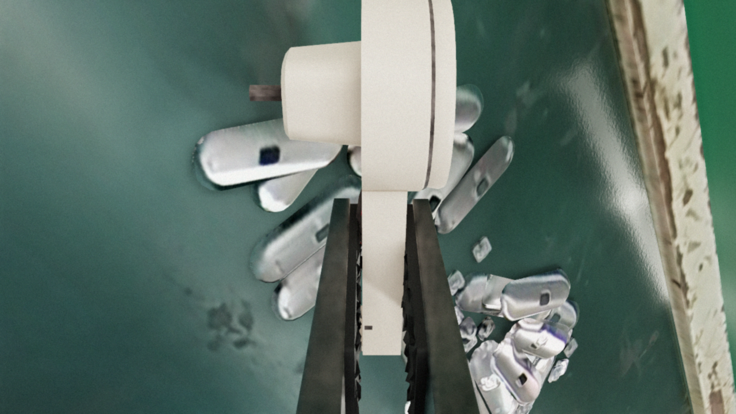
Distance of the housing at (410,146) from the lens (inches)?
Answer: 5.2 inches
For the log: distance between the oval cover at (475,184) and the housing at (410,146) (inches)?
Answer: 6.2 inches
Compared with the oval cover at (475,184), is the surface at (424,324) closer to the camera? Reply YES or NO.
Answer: YES
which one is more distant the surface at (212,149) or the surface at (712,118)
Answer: the surface at (712,118)
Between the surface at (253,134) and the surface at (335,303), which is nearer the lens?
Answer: the surface at (335,303)
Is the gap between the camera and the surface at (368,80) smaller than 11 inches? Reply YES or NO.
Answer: YES
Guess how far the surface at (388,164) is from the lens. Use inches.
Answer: 5.3 inches
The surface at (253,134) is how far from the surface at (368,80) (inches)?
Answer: 3.8 inches
